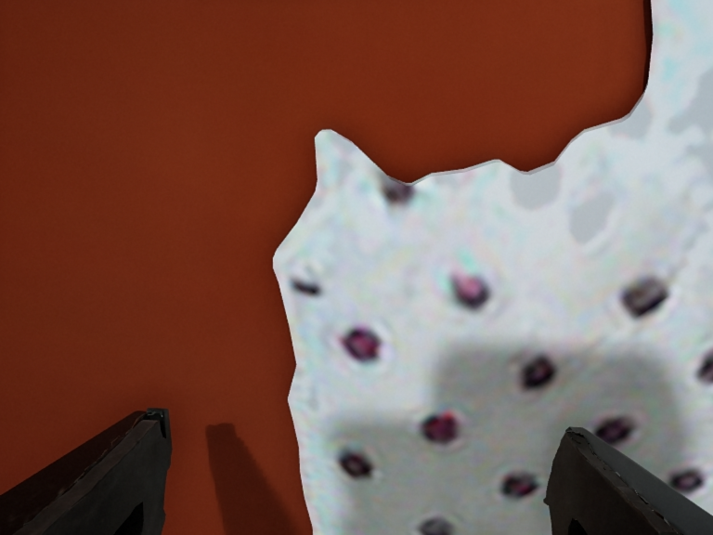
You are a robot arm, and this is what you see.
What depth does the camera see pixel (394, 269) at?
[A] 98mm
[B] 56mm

A

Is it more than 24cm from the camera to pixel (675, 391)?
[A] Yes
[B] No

B

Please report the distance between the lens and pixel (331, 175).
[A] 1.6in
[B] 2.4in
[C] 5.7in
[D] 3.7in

D

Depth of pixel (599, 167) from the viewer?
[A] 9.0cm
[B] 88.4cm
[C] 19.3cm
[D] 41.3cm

A

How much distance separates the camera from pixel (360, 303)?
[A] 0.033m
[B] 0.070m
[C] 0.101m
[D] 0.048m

C

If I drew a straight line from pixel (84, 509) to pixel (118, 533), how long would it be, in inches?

0.9in.

